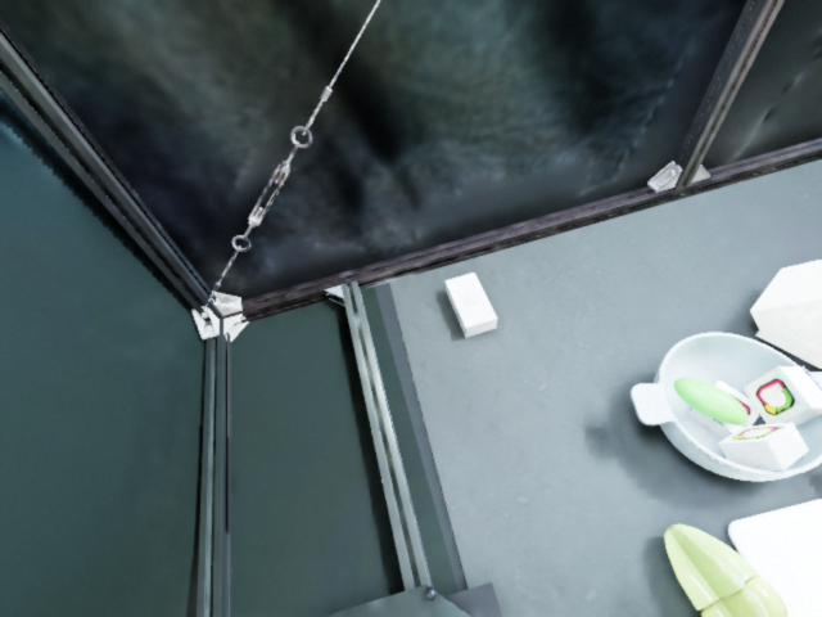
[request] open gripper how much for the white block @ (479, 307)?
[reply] 38 millimeters
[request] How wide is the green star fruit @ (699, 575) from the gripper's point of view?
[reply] 43 millimeters
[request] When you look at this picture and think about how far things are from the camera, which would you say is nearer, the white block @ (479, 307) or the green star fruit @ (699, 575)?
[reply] The green star fruit
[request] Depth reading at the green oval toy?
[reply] 339 millimeters
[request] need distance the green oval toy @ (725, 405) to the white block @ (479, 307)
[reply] 228 millimeters
